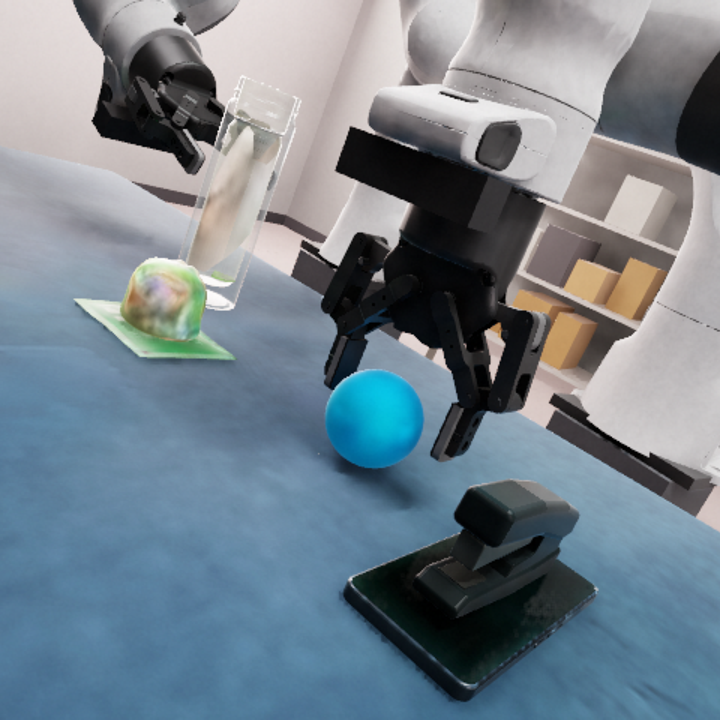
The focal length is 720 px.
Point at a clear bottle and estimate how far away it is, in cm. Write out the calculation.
Position in the image: (266, 110)
Endpoints: (202, 184), (268, 206)
Apparent size = √((268 - 202)² + (206 - 184)²) = 70 px
True size ≈ 6.1 cm
Depth = focal length · true size / apparent size = 720 · 6.1 / 70 = 62.7 cm
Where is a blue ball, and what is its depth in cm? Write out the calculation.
Position in the image: (380, 432)
Endpoints: (325, 418), (424, 418)
Apparent size = 424 - 325 = 99 px
True size ≈ 6.2 cm
Depth = focal length · true size / apparent size = 720 · 6.2 / 99 = 45.1 cm
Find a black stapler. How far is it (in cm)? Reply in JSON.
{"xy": [498, 560], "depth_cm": 35.5}
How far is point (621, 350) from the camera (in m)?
0.784
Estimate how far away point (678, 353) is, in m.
0.717
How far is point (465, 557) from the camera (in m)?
0.323
